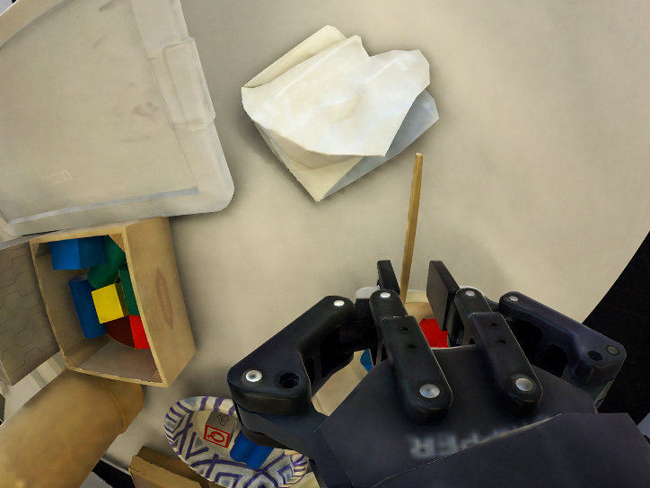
Prompt: Compute the lateral displacement of the white crumpled tissue seen at (x=374, y=113) from the center of the fingertips. (Unit: meters)
Response: left 0.015 meters

Prompt: Compute the lateral displacement of the wooden box seen at (x=171, y=336) from the center of the fingertips.
A. left 0.177 meters
B. right 0.177 meters
Response: A

Prompt: Compute the lateral displacement of the point at (x=561, y=80) from the center of the fingertips.
A. right 0.162 meters
B. left 0.162 meters
Response: A

Prompt: Compute the lateral displacement of the point at (x=64, y=349) from the center of the fingertips.
A. left 0.302 meters
B. right 0.302 meters
Response: A

Prompt: Compute the lateral displacement of the point at (x=301, y=288) from the center of the fingertips.
A. right 0.070 meters
B. left 0.070 meters
Response: B

